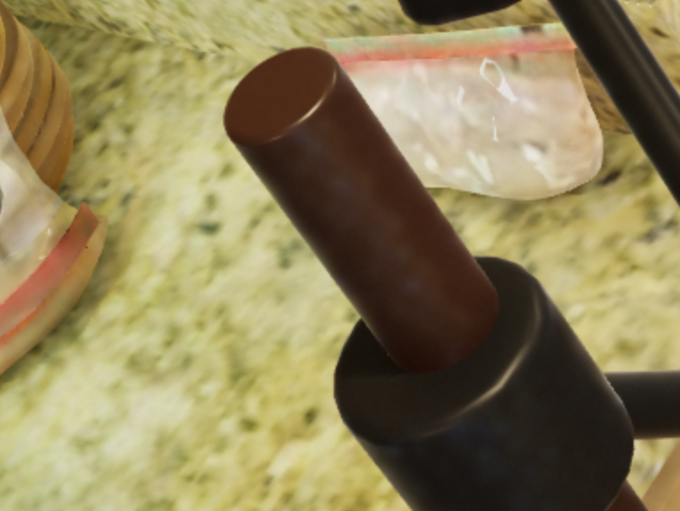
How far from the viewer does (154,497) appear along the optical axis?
155.6cm

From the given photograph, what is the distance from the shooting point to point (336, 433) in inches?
59.92

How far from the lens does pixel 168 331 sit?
5.367ft

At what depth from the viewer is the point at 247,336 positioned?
5.257ft

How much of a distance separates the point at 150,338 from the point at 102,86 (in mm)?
224

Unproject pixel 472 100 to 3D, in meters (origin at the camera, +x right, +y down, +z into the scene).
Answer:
(0.064, -0.075, 1.552)

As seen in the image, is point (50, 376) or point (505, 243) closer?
point (505, 243)

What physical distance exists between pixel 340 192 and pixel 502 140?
90.8 centimetres

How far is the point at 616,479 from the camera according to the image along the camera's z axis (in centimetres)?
69.1

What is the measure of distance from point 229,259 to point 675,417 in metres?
0.931

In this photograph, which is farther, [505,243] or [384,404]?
[505,243]

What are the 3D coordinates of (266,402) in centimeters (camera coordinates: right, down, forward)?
(-3.6, 7.2, 156.1)

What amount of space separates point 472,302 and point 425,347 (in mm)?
14

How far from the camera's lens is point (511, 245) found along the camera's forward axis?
155.0 cm

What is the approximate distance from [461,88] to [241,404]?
189 mm

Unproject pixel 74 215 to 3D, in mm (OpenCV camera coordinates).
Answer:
(-140, -21, 1681)

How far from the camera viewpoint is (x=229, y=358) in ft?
5.243

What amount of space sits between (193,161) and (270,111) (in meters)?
1.089

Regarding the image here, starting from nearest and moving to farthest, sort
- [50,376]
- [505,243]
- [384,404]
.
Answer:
[384,404] < [505,243] < [50,376]

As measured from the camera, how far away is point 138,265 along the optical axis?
1685 millimetres

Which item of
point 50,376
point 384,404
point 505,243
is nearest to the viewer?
point 384,404

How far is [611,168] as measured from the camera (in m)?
1.551
